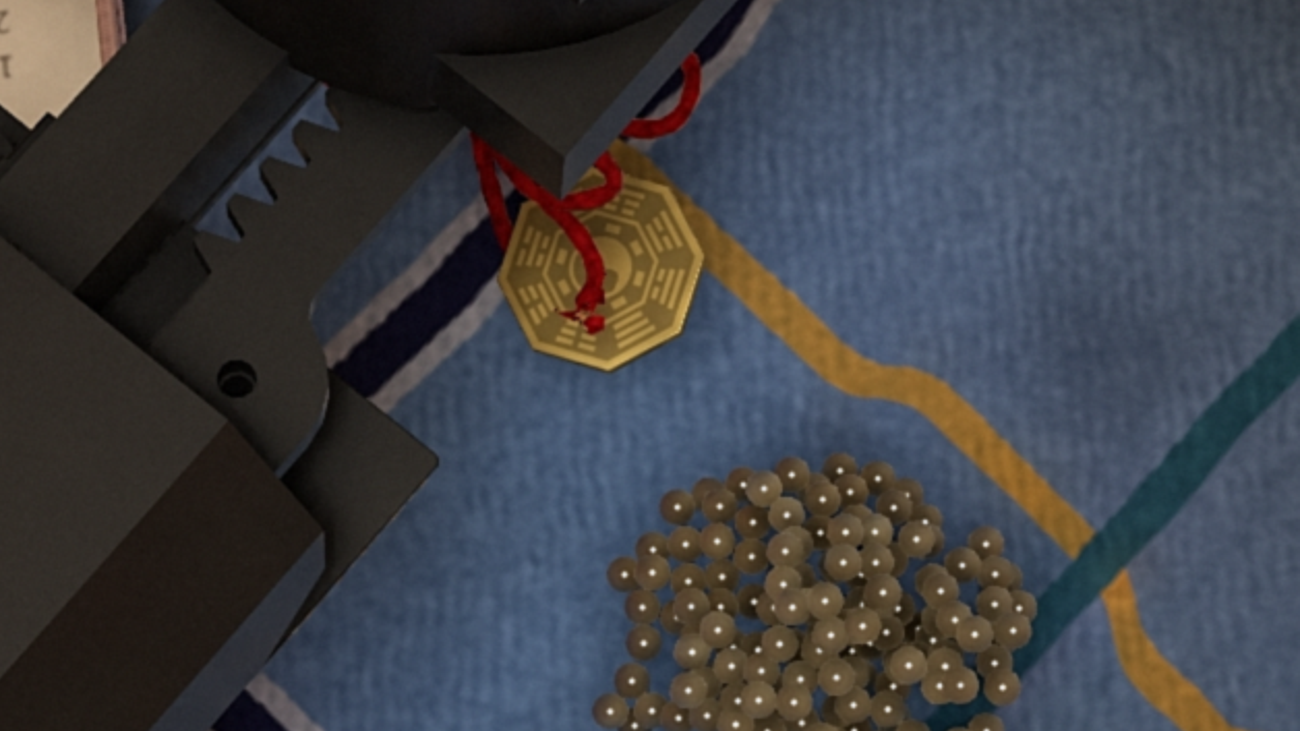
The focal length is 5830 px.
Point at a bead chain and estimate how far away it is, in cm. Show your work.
Pixel: (779, 601)
Opposite edges: (625, 611), (1012, 668)
Apparent size = √((1012 - 625)² + (668 - 611)²) = 391 px
Physical size ≈ 4.7 cm
Distance = focal length × physical size / apparent size = 5830 × 4.7 / 391 = 70.1 cm
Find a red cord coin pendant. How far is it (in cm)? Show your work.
Pixel: (601, 305)
Opposite edges: (501, 246), (701, 276)
Apparent size = √((701 - 501)² + (276 - 246)²) = 202 px
Physical size ≈ 2.5 cm
Distance = focal length × physical size / apparent size = 5830 × 2.5 / 202 = 72.2 cm
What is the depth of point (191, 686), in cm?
43.3
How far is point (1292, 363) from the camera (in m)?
0.694
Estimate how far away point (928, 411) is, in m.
0.698
